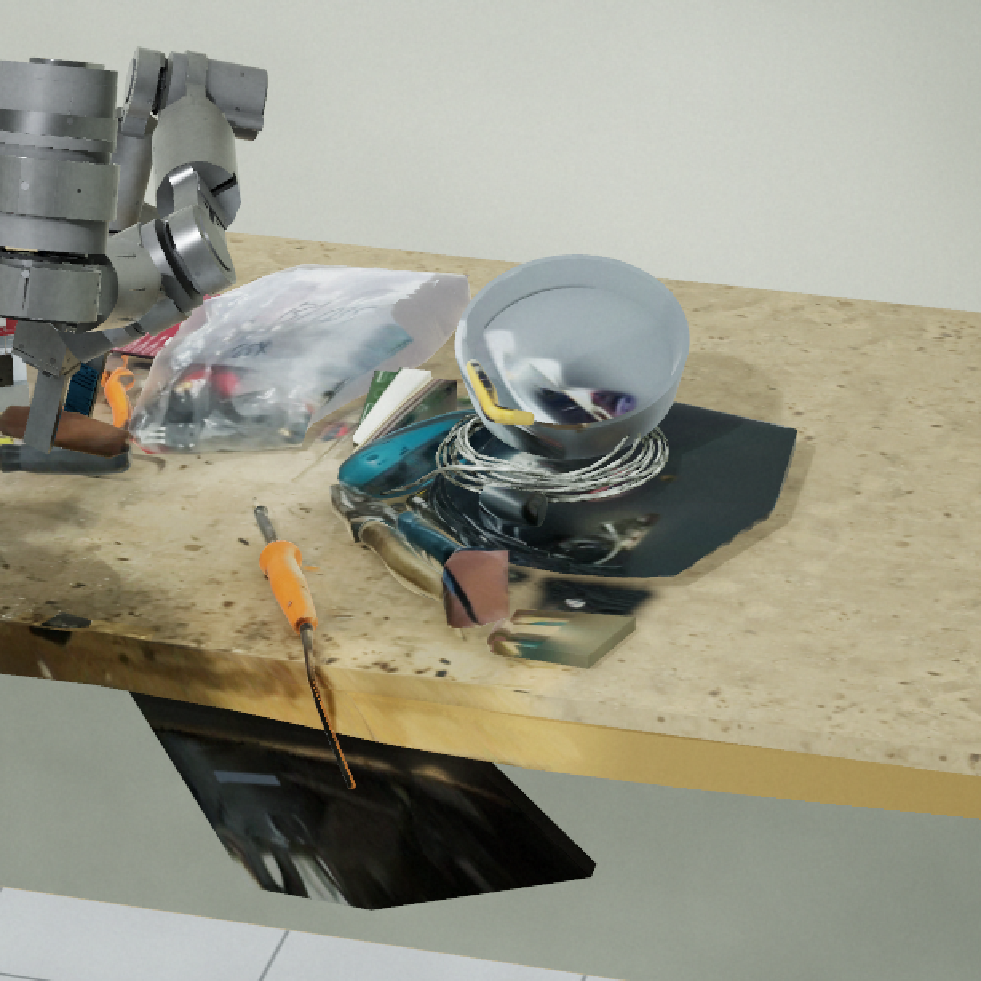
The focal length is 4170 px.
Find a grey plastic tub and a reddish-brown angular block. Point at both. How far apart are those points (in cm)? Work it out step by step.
Grey plastic tub: pixel (582, 326), depth ≈ 328.5 cm
Reddish-brown angular block: pixel (481, 583), depth ≈ 308.3 cm
Difference across the image ≈ 22.2 cm
Depth difference = 328.5 − 308.3 = 20.2 cm
Straight-line distance = √(difference across the image² + depth difference²) = √(22.2² + 20.2²) = 30.0 cm
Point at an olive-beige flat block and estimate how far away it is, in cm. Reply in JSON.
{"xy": [593, 638], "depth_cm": 303.7}
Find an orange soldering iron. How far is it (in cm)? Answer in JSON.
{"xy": [283, 583], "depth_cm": 308.8}
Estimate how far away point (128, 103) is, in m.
3.03
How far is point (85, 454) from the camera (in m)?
3.28
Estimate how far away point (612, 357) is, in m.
3.26
